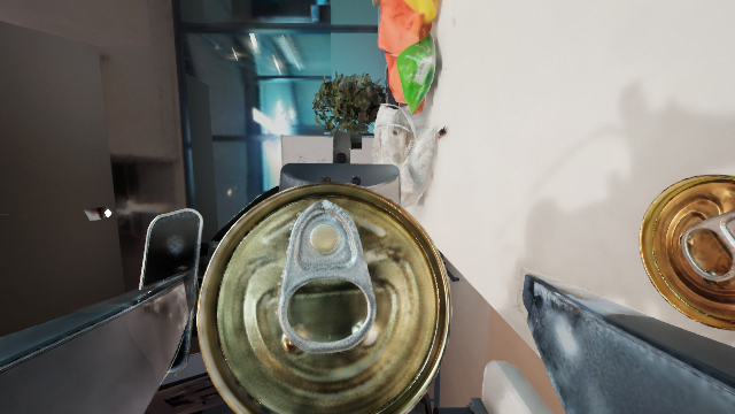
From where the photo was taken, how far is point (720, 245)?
0.11m

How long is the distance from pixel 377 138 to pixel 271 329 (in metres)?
0.71

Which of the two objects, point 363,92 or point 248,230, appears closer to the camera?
point 248,230

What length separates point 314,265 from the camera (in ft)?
0.24

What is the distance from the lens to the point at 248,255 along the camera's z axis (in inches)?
2.89

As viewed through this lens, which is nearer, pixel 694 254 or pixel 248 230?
pixel 248 230

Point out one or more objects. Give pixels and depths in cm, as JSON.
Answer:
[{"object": "can", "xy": [349, 324], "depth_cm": 7.2}, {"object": "green packet", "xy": [416, 84], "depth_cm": 65.2}, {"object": "potted plant", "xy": [364, 100], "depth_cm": 90.5}]

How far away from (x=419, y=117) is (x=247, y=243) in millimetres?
743

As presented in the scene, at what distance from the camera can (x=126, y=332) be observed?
6.0 centimetres

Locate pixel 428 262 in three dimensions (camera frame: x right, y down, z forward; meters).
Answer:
(0.015, 0.013, 0.076)

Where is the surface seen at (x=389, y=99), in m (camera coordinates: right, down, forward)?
(0.062, -0.297, 0.885)

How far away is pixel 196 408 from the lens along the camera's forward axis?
1.083 feet

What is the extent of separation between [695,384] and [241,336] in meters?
0.08

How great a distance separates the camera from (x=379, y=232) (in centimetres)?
7.6

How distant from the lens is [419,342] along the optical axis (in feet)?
0.23

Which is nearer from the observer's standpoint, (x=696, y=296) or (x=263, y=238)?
(x=263, y=238)

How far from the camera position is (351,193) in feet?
0.25
